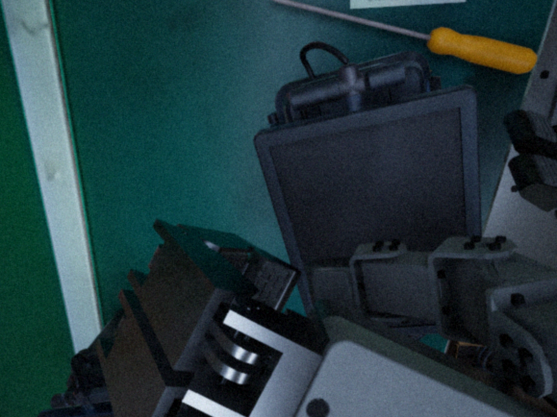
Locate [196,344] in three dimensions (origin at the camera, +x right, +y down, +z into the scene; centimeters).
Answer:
(-2.2, 3.6, 10.0)

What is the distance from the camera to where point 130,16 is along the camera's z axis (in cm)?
32.0

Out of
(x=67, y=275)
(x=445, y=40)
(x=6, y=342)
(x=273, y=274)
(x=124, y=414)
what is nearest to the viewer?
(x=124, y=414)

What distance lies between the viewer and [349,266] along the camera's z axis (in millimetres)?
174

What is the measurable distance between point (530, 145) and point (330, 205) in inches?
4.72

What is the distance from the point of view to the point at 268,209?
0.38 metres

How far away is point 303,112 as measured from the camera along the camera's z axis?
227mm

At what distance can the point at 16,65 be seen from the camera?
0.34 metres

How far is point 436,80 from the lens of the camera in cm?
23.8

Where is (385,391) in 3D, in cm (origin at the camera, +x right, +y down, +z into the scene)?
(2.5, 4.2, 8.8)

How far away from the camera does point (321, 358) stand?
8.9 centimetres

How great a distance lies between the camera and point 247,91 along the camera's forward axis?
33.5 centimetres

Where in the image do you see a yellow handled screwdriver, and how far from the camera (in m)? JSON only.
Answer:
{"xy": [474, 46], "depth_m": 0.290}

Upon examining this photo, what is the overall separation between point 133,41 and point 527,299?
0.34m

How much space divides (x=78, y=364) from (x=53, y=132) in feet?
0.74

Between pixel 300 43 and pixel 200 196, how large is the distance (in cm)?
16.8

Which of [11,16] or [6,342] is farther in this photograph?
[6,342]

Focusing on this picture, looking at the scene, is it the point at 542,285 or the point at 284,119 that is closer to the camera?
the point at 542,285
